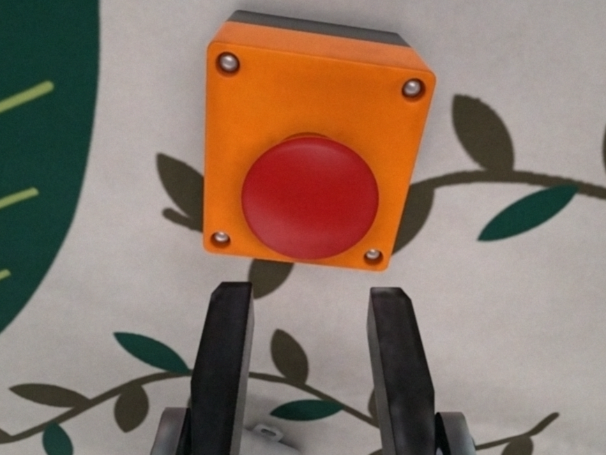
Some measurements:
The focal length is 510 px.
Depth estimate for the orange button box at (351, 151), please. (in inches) 5.9
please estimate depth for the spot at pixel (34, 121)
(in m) 0.232
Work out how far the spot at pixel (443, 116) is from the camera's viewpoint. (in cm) 22.9
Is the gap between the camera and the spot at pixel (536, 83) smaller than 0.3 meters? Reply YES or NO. YES.
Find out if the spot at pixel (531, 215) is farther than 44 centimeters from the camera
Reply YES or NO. NO.
